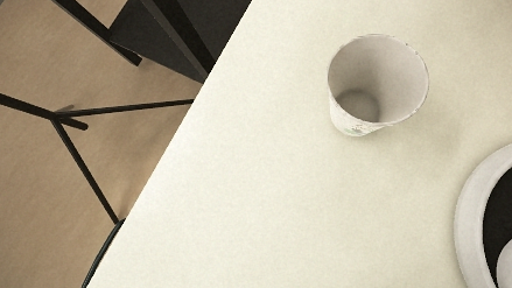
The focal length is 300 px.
width across the paper cup @ column 388, row 83: 3 inches
camera-to-round tray @ column 479, row 224 distance: 11 inches
